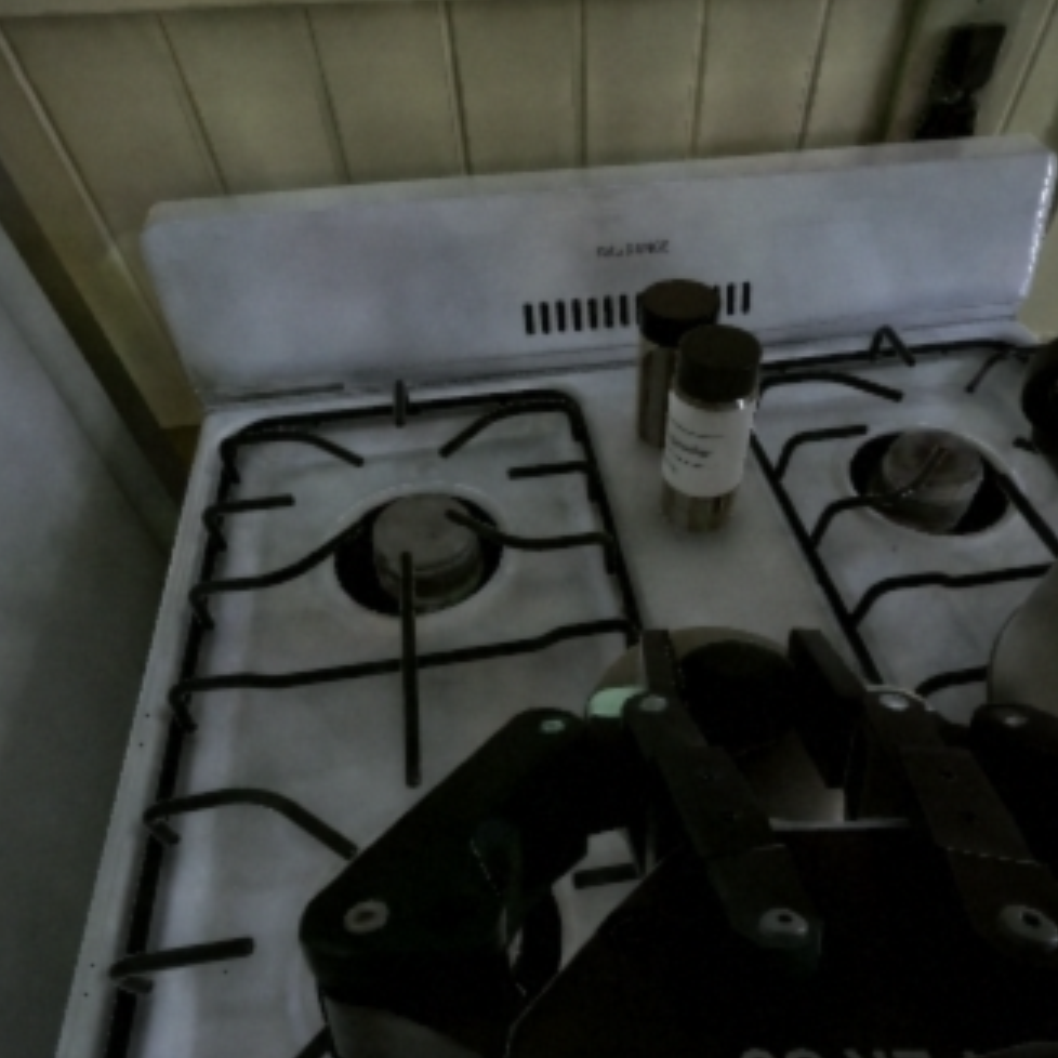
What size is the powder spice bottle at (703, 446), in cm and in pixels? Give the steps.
Real span: about 11.0 cm
Endpoints: (687, 534), (726, 325)
Span in the image = sqrt((726 - 687)^2 + (534 - 325)^2) = 213 px
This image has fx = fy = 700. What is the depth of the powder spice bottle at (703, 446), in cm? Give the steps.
Depth = focal length * real span / span in the image = 700 * 11.0 / 213 = 36.2 cm
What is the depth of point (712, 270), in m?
0.475
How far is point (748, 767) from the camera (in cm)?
17.1
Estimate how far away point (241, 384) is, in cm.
46.6
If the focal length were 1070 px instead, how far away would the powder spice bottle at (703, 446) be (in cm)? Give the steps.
Depth = focal length * real span / span in the image = 1070 * 11.0 / 213 = 55.3 cm
